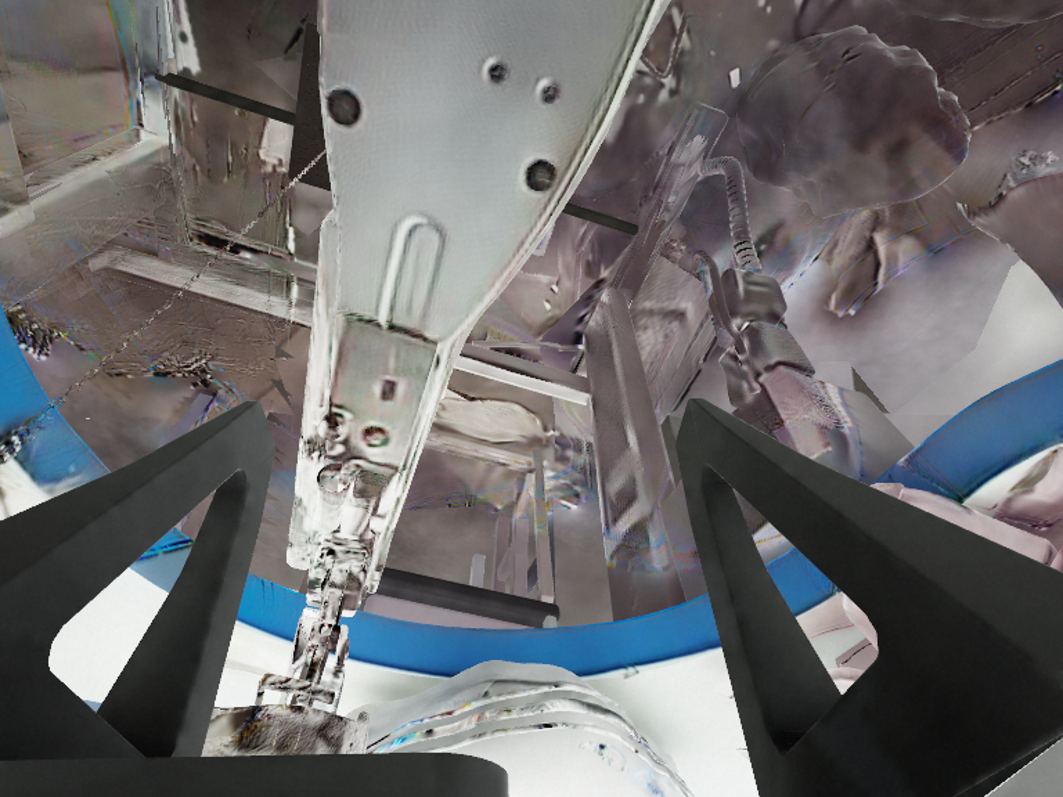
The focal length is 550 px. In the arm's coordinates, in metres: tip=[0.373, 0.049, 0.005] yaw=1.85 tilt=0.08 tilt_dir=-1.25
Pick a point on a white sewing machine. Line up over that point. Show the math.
White sewing machine: pixel (422, 252)
Where the gripper would land: (493, 292)
Gap right in the image ~ -0.020 m
Gap up in the image ~ 0.012 m
Image right, in the arm's axes = (cos(yaw), sin(yaw)) = (cos(1.85), sin(1.85)) = (-0.276, 0.961)
Image up, in the arm's axes = (-sin(yaw), cos(yaw)) = (-0.961, -0.276)
Move = gap right * image right + gap up * image up = -0.020 * (-0.276, 0.961) + 0.012 * (-0.961, -0.276) = (-0.006, -0.023) m
New position = tip + move = (0.373, 0.049) + (-0.006, -0.023) = (0.367, 0.026) m
Length of the move = sqrt((-0.006)**2 + (-0.023)**2) = 0.024 m
Lined up already (within 0.02 m)? 0.024 >= 0.02, so no
